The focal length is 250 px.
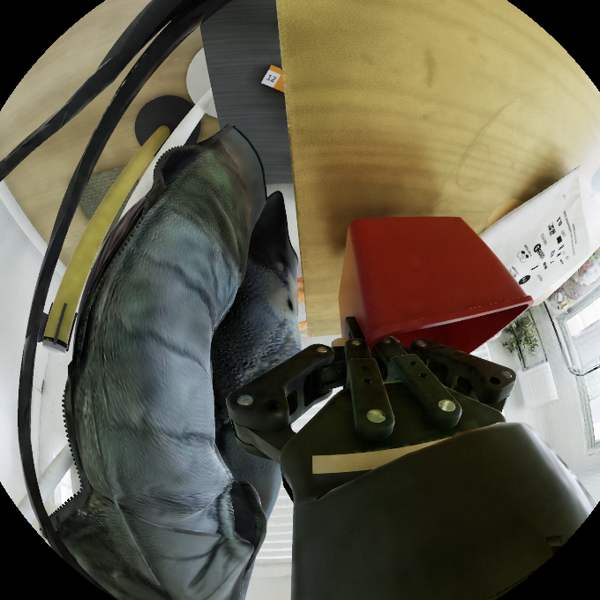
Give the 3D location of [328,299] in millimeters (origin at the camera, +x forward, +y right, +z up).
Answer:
(320, 37, 1)

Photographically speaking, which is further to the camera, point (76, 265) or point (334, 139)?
point (76, 265)

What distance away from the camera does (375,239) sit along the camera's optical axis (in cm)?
15.1

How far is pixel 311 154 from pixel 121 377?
0.665 ft

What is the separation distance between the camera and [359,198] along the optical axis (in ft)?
0.595

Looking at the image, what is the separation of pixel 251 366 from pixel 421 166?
10.98 inches

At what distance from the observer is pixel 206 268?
8.67 inches

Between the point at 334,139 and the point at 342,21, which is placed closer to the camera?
the point at 342,21

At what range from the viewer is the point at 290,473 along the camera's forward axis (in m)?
0.057

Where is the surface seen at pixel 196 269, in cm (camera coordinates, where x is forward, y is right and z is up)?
(20.9, -9.4, 2.7)

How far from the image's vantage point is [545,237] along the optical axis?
0.201m

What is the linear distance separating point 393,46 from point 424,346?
6.65 inches

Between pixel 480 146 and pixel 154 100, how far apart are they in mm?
1153

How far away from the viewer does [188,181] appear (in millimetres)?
225

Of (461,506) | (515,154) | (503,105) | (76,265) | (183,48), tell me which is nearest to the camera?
(461,506)

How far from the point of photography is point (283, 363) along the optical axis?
0.347ft

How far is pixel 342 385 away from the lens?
120 mm

